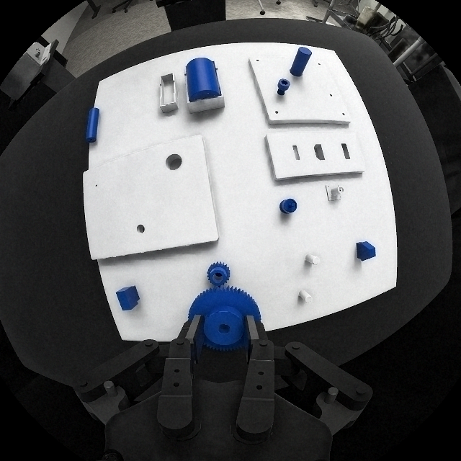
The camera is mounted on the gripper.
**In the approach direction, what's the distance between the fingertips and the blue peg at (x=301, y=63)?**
19 millimeters.

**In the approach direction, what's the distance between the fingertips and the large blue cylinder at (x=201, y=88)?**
20 millimeters.

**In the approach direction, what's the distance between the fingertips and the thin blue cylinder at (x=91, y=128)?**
40 millimeters.

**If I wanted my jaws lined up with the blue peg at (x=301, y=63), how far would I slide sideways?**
Right 87 millimeters.

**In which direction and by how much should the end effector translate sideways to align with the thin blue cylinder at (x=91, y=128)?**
Left 171 millimeters.

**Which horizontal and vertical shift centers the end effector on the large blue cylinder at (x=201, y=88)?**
Left 23 millimeters; up 216 millimeters.

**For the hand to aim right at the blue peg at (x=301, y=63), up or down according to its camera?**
Up.

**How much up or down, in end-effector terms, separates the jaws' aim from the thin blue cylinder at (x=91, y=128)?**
Up 205 millimeters.

